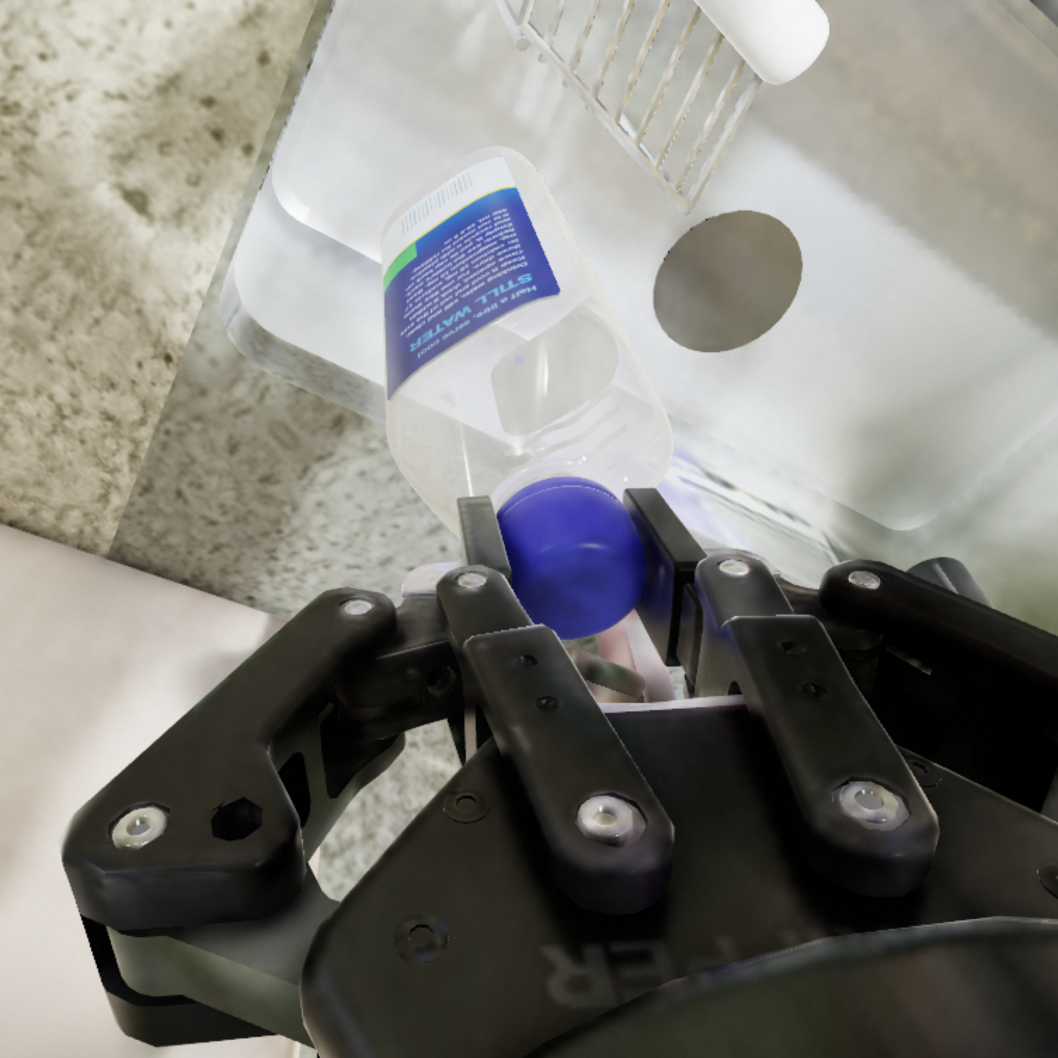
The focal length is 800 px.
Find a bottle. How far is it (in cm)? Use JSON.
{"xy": [514, 358], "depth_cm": 17.0}
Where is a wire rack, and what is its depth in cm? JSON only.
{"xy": [522, 34], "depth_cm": 33.8}
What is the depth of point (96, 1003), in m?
0.32
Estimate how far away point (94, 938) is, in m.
0.09
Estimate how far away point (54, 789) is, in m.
0.36
